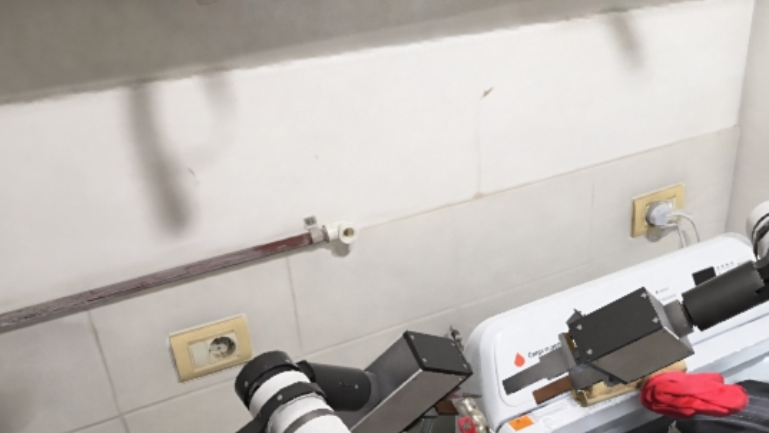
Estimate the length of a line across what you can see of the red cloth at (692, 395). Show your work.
True span ≈ 16.4 cm
Opposite edges: (640, 395), (747, 395)
Span in the image = 747 - 640 = 107 px
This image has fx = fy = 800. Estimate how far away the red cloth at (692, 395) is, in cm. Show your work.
Depth = focal length · true span / span in the image = 800 · 16.4 / 107 = 122.6 cm
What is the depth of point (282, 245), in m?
1.230
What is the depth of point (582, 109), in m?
1.395
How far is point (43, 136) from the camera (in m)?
1.033
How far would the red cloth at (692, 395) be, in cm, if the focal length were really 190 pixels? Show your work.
Depth = focal length · true span / span in the image = 190 · 16.4 / 107 = 29.1 cm
